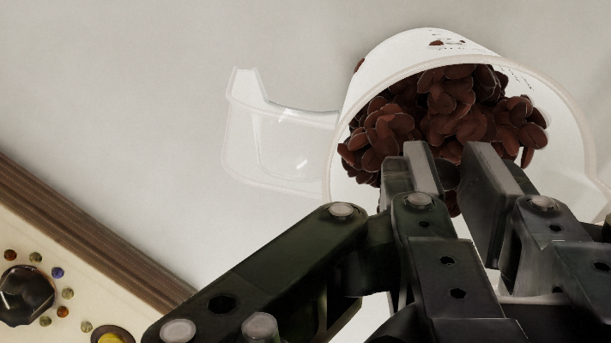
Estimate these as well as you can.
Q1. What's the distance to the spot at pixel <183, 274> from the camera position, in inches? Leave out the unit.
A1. 11.5

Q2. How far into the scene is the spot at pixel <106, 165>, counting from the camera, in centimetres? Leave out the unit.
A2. 26.8

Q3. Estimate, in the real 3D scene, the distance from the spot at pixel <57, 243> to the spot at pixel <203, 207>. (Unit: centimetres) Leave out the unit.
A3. 6.9

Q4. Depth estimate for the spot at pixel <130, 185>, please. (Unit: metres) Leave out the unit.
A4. 0.272

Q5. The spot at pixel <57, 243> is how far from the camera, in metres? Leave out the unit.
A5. 0.252

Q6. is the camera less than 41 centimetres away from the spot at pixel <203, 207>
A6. Yes.

